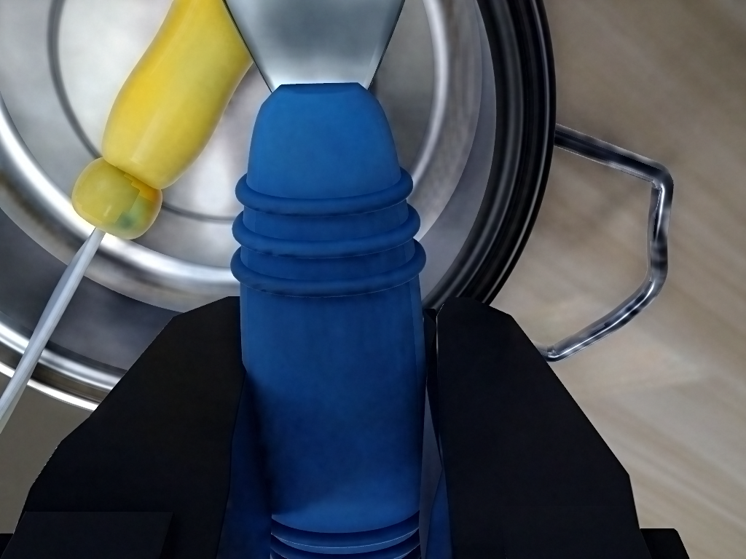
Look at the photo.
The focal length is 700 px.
Along the tool axis, the knife sits beyond the tool tip by 0.6 cm.
Lining my fingers up with the knife takes a sideways move of 1.6 cm left.
